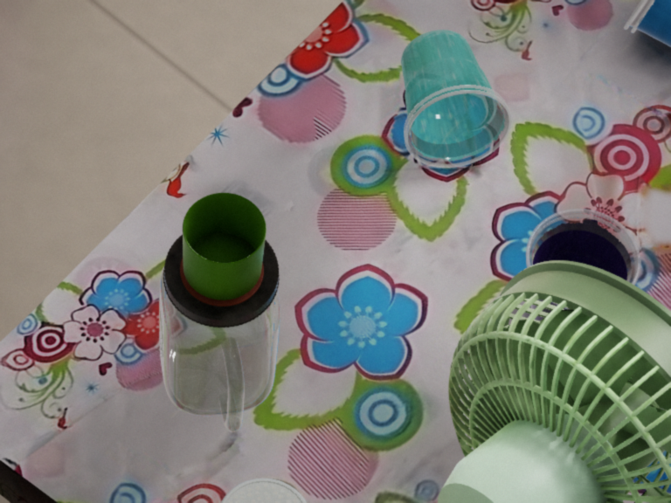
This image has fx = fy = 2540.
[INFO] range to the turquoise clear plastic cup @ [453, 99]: 1.87 m.
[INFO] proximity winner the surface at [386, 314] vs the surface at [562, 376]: The surface at [562, 376].
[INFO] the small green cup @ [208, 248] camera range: 1.63 m.
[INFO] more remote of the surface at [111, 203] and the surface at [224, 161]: The surface at [111, 203].
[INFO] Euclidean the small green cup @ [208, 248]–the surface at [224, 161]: 0.22 m.
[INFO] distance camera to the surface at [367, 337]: 1.77 m.
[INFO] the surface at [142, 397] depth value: 1.73 m.
